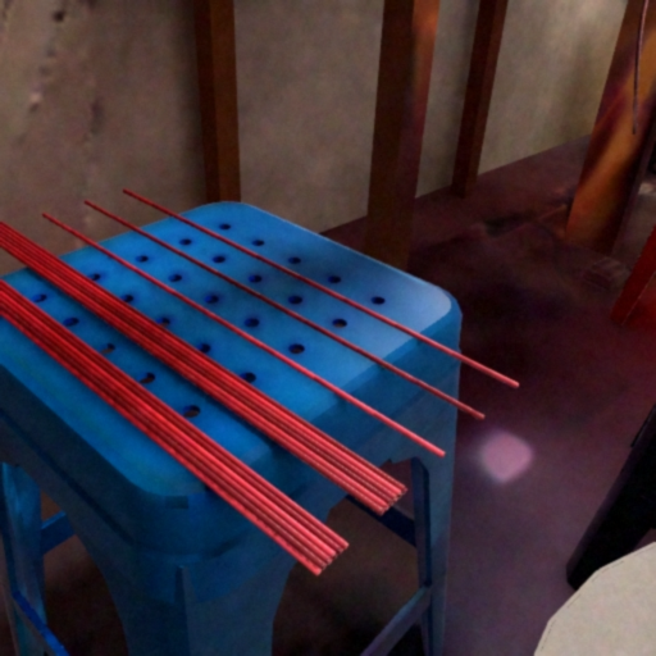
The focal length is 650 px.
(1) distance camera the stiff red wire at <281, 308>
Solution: 44.5 cm
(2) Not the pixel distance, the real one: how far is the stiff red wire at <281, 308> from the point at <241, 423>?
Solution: 11.5 cm
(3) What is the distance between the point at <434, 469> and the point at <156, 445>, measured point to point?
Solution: 25.0 cm
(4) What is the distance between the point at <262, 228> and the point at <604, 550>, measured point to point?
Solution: 54.9 cm
